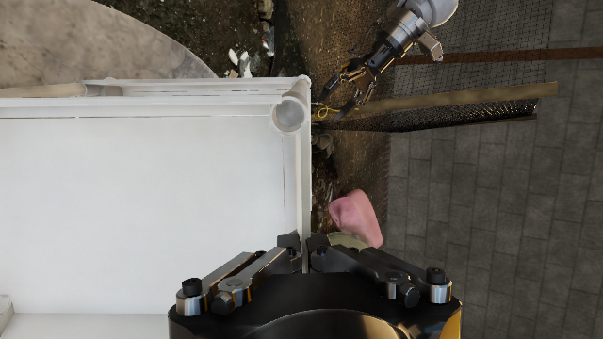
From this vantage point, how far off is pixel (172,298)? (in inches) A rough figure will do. Depth: 11 in.
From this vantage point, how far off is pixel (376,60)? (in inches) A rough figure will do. Depth: 29 in.
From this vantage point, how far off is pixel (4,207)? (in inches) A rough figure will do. Depth: 10 in.
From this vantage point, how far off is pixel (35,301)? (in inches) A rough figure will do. Depth: 11 in.
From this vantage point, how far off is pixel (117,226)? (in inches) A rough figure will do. Depth: 10 in.
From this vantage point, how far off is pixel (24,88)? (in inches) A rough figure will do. Depth: 13 in.
